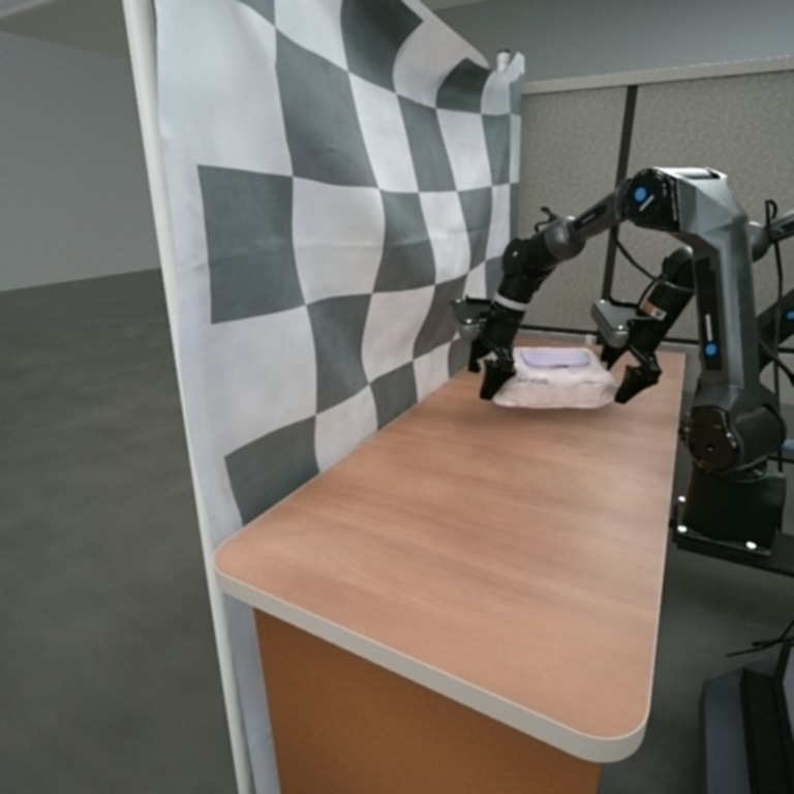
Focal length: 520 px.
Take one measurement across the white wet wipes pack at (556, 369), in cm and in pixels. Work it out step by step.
True size ≈ 11.1 cm
Edge pixels: (556, 348), (556, 408)
Size in pixels = 408 - 348 = 60 px
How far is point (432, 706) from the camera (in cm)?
51.7
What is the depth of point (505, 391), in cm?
89.4
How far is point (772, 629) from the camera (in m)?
1.424
